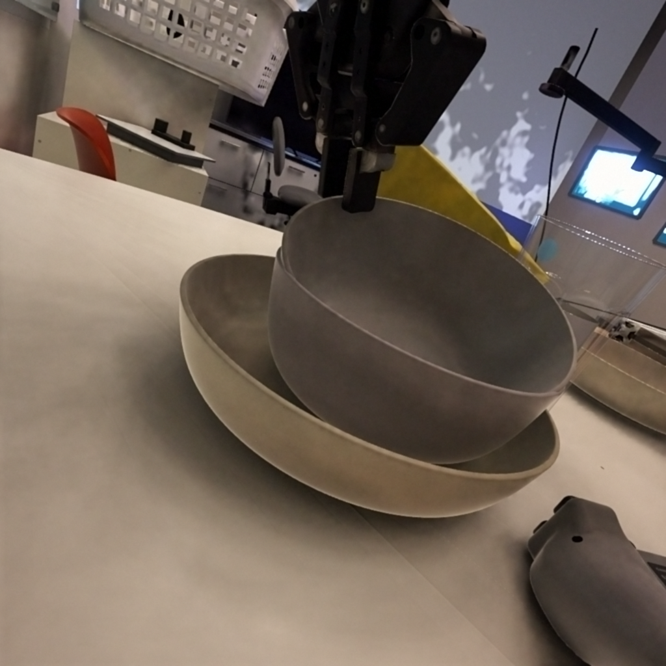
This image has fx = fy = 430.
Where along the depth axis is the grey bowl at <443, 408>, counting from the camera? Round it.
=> It's 17 centimeters away.
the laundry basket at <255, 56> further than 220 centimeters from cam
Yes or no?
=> No
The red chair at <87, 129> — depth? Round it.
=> Its depth is about 74 centimeters.
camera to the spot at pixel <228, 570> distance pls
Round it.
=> It's roughly 14 centimeters from the lens.
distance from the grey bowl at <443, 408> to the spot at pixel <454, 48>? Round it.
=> That's roughly 15 centimeters.
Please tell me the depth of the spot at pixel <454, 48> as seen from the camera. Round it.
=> 18 centimeters from the camera.
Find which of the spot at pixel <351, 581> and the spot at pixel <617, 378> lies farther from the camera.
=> My answer is the spot at pixel <617, 378>.
